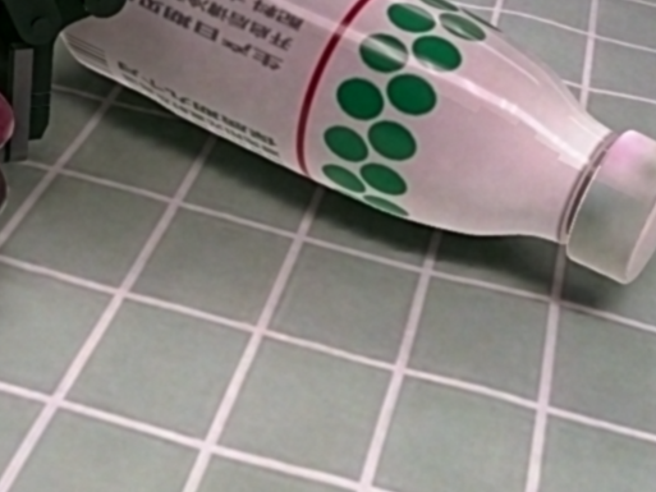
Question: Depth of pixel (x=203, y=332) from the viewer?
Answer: From where the picture was taken, pixel (x=203, y=332) is about 36.8 centimetres away.

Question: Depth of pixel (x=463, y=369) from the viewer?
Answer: From the viewpoint of this photo, pixel (x=463, y=369) is 37.4 centimetres away.

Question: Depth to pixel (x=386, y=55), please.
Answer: The camera depth at pixel (x=386, y=55) is 39.2 centimetres.

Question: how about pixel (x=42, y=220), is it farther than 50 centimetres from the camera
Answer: No.

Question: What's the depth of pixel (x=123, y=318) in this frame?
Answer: Pixel (x=123, y=318) sits 36.8 centimetres from the camera.

